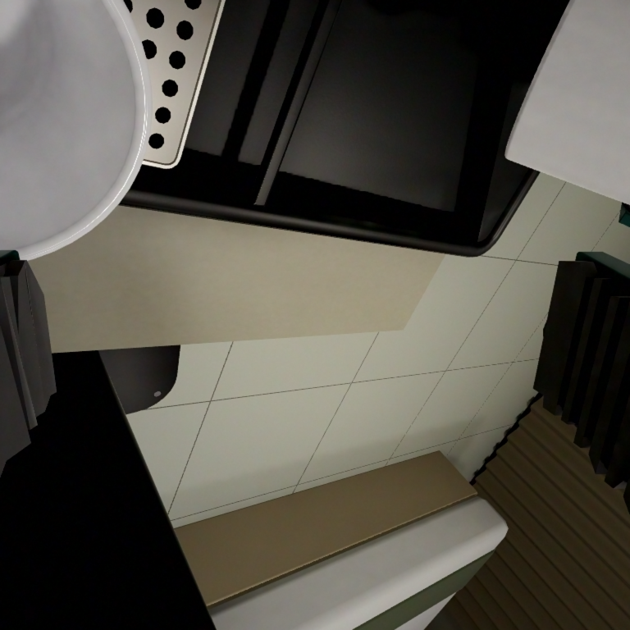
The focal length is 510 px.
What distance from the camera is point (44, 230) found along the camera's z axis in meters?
0.107

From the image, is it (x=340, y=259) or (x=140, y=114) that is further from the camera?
(x=340, y=259)

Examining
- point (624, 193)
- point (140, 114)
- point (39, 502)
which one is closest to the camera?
point (140, 114)

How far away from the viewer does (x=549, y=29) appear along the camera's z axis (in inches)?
9.62

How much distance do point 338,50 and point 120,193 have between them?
15.2 centimetres

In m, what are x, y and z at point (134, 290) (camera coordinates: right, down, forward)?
(-0.085, -0.011, 0.237)

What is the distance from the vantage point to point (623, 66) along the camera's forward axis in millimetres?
132

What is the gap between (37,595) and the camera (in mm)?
351

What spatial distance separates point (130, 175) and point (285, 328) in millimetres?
211

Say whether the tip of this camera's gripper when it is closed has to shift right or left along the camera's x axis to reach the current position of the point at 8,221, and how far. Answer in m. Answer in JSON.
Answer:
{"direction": "left", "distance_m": 0.064}

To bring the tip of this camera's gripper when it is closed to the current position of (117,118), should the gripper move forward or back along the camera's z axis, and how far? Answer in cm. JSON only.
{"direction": "forward", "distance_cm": 2.7}

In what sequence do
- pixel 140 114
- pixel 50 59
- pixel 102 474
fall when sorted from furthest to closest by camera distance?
pixel 102 474 → pixel 50 59 → pixel 140 114

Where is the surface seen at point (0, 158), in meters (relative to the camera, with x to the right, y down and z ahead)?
(-0.080, -0.040, 0.129)

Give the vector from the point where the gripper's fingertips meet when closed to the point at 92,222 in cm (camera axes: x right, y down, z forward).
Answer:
(-4.5, -2.1, 2.6)

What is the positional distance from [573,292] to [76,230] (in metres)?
0.095

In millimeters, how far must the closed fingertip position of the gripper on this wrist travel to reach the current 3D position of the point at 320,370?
1732

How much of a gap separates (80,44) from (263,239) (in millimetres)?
145

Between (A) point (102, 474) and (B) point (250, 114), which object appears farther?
(A) point (102, 474)

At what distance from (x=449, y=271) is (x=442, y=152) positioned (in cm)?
164.1

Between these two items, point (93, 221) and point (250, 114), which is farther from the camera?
point (250, 114)

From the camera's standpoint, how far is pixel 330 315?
329mm

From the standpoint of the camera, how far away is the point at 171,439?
158.5 centimetres

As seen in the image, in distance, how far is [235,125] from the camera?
21.4cm

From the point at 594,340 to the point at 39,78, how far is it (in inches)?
5.63

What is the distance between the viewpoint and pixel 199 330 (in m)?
0.275

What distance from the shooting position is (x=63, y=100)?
13.1 cm

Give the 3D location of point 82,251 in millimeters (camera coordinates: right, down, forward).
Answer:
(-97, -27, 212)
